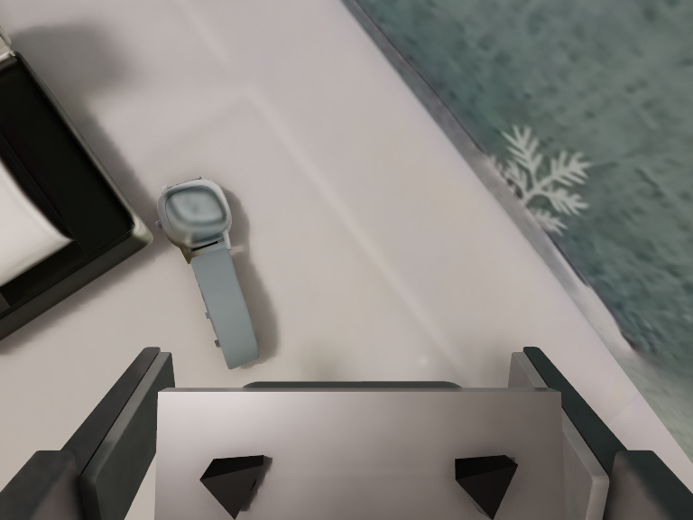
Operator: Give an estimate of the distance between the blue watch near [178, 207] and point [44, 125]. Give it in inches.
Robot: Approx. 2.7 in
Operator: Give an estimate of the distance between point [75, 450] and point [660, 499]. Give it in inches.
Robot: Approx. 4.0 in
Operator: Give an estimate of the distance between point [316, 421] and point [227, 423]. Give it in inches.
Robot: Approx. 0.2 in
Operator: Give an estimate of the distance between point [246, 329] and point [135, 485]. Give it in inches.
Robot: Approx. 5.4 in
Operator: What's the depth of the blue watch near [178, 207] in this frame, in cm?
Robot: Approx. 27.0 cm
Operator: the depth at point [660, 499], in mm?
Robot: Approx. 86 mm
